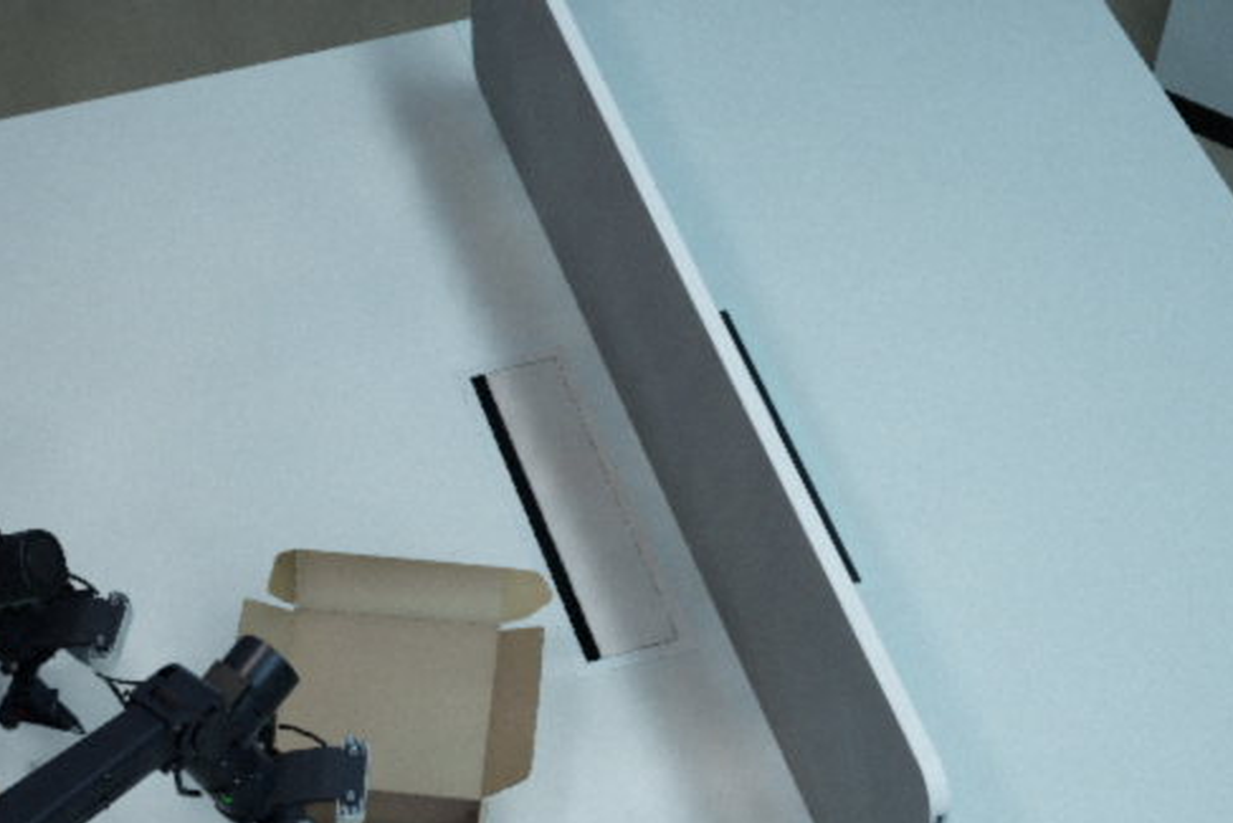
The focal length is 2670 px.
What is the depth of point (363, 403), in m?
2.712
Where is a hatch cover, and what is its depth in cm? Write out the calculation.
Position in the image: (545, 411)
Opposite edges: (547, 521), (615, 492)
Apparent size = sqrt((615 - 547)^2 + (521 - 492)^2) = 74 px
Real size: about 7.6 cm
Depth = focal length * real size / apparent size = 2670 * 7.6 / 74 = 274.2 cm
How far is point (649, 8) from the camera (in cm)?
306.1
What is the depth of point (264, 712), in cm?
215.5
